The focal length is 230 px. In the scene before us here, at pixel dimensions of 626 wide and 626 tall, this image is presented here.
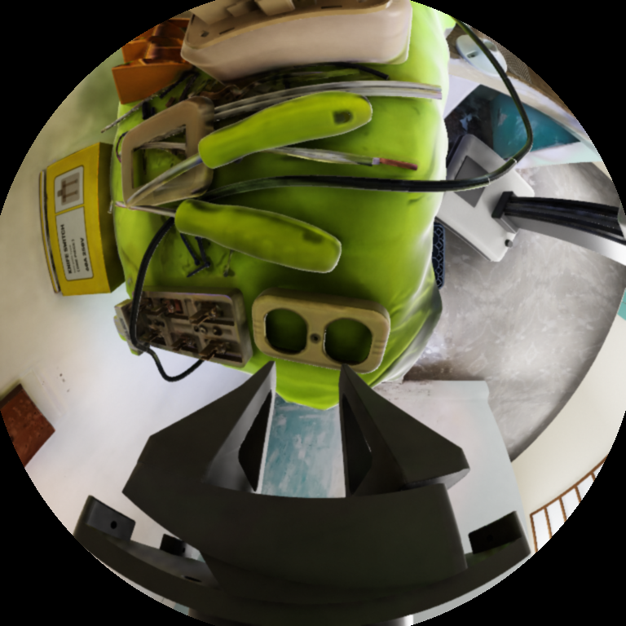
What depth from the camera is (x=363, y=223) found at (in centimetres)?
11.2

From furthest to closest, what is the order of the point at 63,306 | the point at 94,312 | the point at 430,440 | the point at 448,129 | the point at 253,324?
the point at 448,129 > the point at 94,312 > the point at 63,306 > the point at 253,324 > the point at 430,440

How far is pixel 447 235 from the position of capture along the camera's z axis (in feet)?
3.307

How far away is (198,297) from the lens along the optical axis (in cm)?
14.5

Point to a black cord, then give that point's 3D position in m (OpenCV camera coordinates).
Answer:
[458,183], at (0.074, -0.065, 0.085)

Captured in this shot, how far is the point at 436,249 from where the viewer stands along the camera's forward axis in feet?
2.898

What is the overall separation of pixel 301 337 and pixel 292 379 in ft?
0.132

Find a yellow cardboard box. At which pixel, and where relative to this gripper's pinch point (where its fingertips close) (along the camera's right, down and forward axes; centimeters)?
(84, 241), offset (-23.4, -10.4, 2.5)

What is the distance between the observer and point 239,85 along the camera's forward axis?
3.34 inches

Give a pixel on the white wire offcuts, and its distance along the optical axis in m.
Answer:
[421,92], 0.067 m

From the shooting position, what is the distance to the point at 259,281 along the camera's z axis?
0.477 ft

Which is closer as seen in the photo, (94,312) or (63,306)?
(63,306)

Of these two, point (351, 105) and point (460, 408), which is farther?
point (460, 408)

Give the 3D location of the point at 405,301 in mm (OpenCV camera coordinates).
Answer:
(61, -8, 141)

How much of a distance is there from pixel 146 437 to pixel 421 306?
0.546m

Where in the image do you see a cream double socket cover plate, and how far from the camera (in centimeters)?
(317, 320), 12.9 centimeters

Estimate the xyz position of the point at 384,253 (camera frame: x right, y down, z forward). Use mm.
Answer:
(40, -34, 120)

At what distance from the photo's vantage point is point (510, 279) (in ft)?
3.245

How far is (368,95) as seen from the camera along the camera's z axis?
0.253 feet

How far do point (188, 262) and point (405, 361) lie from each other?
0.641 feet

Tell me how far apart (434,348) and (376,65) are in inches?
59.00
